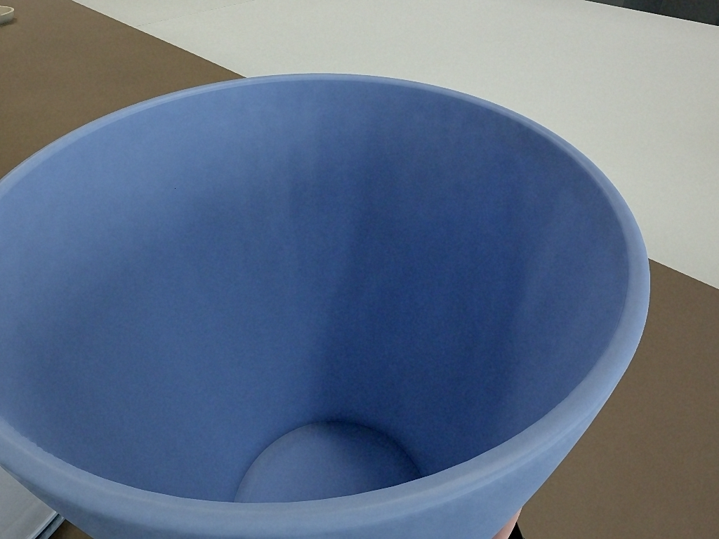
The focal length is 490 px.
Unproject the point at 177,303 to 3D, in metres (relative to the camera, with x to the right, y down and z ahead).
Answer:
(-0.038, 0.007, 0.103)

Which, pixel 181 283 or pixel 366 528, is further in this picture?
pixel 181 283

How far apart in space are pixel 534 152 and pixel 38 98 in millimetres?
752

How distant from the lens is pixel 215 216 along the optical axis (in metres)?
0.102

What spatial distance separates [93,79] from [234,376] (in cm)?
72.9

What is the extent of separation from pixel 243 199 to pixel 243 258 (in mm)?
15

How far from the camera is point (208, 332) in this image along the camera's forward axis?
0.371 ft

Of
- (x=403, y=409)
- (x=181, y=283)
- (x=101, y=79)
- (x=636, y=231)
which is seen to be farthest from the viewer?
(x=101, y=79)

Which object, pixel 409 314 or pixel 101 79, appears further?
pixel 101 79

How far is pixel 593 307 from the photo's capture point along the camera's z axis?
0.208ft

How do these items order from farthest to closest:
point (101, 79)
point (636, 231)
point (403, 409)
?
point (101, 79) → point (403, 409) → point (636, 231)

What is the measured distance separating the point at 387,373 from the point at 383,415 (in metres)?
0.017

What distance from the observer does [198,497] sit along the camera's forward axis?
0.113 metres

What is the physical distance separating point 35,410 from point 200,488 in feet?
0.215

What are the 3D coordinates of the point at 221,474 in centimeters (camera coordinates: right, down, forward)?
(-3.6, 5.3, 12.7)

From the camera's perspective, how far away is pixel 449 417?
0.120 m

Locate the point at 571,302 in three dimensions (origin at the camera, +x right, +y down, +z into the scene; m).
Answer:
(0.031, 0.005, 0.072)

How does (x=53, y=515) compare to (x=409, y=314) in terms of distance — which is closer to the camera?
(x=409, y=314)

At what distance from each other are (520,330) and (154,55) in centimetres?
84.3

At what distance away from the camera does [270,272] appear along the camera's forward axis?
117 mm

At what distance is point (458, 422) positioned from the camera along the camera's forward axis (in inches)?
4.57

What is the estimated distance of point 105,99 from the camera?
0.644 meters

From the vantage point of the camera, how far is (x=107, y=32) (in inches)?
33.65
